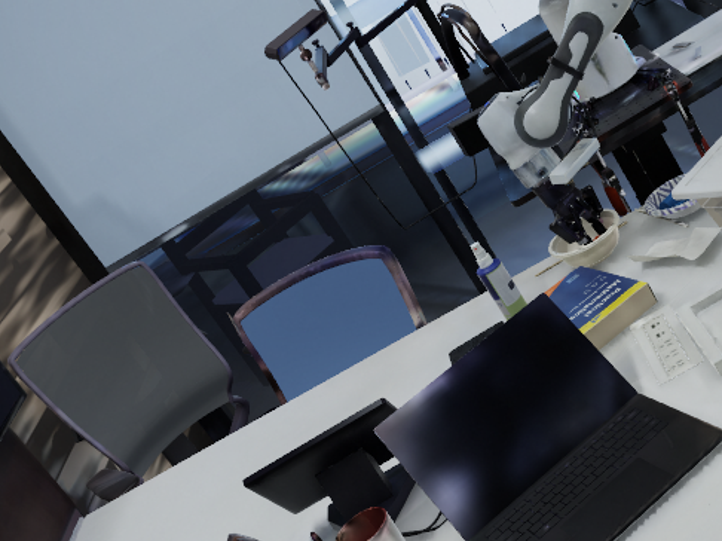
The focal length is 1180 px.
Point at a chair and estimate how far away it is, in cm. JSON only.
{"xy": [137, 338], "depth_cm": 324.6}
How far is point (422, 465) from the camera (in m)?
1.752
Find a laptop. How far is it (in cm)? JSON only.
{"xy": [502, 454], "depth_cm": 176.3}
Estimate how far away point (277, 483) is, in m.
1.874
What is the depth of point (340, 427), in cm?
183.4
